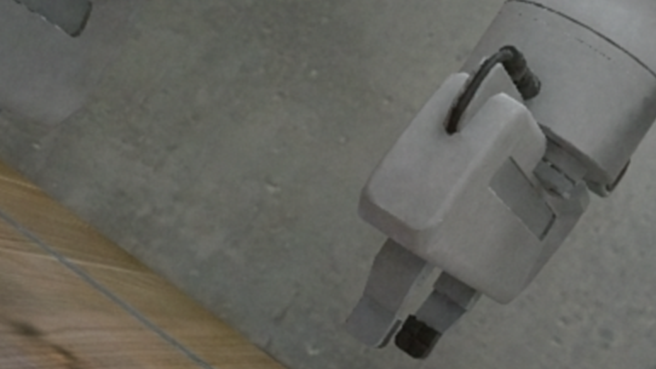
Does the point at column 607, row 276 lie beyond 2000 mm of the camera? No
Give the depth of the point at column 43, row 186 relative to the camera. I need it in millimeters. 1146 mm
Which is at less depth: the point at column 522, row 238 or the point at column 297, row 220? The point at column 522, row 238
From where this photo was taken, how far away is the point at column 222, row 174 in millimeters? 1102 mm
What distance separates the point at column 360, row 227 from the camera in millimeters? 1061 mm
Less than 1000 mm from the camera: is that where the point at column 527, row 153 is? Yes
